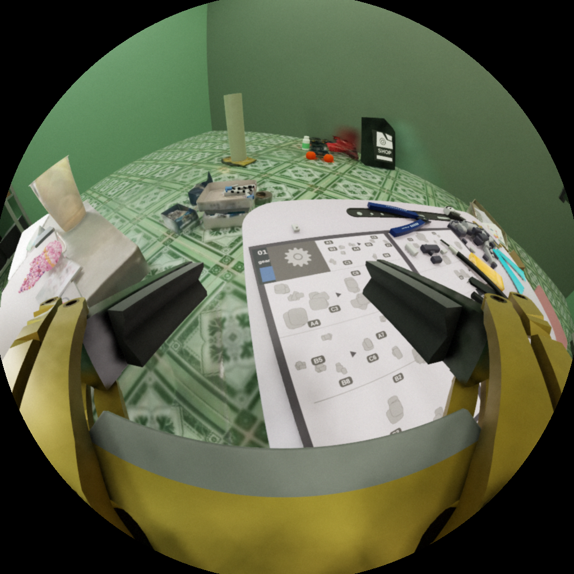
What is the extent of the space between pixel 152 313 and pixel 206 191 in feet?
2.568

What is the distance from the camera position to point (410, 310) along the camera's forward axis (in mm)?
70

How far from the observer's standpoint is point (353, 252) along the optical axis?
0.739 ft

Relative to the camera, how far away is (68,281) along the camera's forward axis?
0.211 metres

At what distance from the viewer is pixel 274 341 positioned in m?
0.159

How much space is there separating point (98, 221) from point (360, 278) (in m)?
0.606

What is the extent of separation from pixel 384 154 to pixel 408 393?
160.3cm

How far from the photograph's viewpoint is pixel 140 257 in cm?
29.9

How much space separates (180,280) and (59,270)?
1.471 feet

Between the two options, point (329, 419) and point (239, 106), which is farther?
point (239, 106)

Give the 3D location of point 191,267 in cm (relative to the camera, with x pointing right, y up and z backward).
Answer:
(-4.9, 1.0, -9.5)

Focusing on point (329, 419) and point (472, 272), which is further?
point (472, 272)

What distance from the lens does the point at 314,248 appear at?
8.89 inches

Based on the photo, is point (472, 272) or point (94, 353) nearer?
point (94, 353)

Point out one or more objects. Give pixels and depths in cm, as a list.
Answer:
- tall pale cylinder [236, 125]: 89.6 cm
- grey open box [205, 203]: 61.3 cm
- small open box [181, 216]: 66.7 cm
- black hobby knife [450, 248]: 24.3 cm
- tall yellow cup [74, 209]: 31.9 cm
- black bag [376, 147]: 111.1 cm

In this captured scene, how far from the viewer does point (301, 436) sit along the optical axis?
0.115 meters

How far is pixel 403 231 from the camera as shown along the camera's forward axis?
24.7 centimetres

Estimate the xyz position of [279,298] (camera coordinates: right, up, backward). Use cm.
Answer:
(-0.6, -1.0, -18.4)
